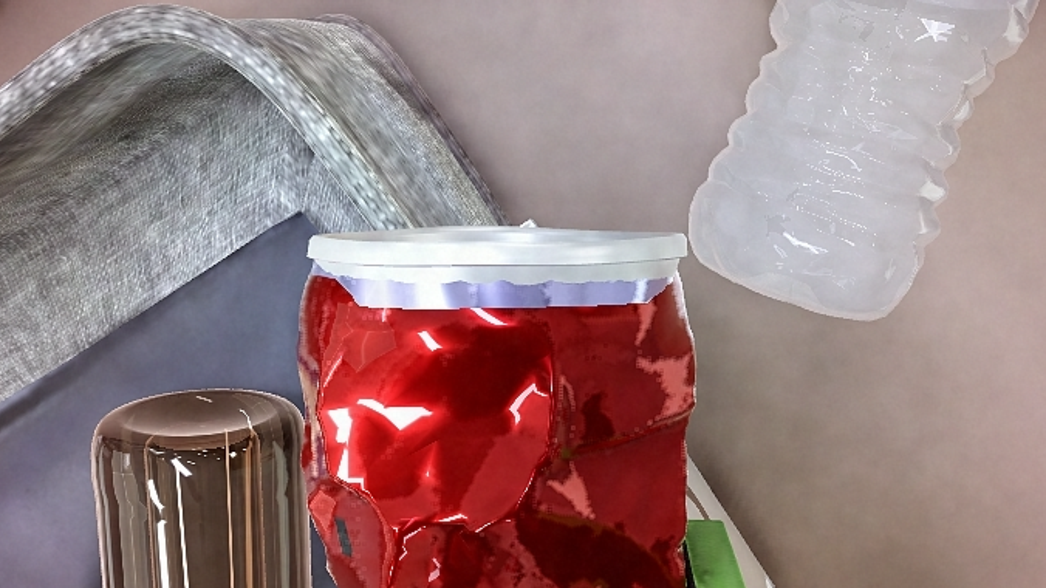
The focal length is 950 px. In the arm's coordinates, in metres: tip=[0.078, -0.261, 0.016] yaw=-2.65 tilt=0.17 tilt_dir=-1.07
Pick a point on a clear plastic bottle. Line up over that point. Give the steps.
Clear plastic bottle: pixel (878, 79)
Where the gripper would land: (530, 391)
Error right in the image ≈ 0.074 m
Error up in the image ≈ 0.077 m
Image right, in the arm's axes = (cos(yaw), sin(yaw)) = (cos(-2.65), sin(-2.65)) = (-0.882, -0.472)
Image up, in the arm's axes = (-sin(yaw), cos(yaw)) = (0.472, -0.882)
Move = error right × image right + error up × image up = 0.074 × (-0.882, -0.472) + 0.077 × (0.472, -0.882) = (-0.029, -0.103) m
Target = tip + move = (0.078, -0.261) + (-0.029, -0.103) = (0.049, -0.364) m
Length of the move = √((-0.029)² + (-0.103)²) = 0.107 m
Lined up before the move (within 0.02 m)? 0.107 ≥ 0.02, so no
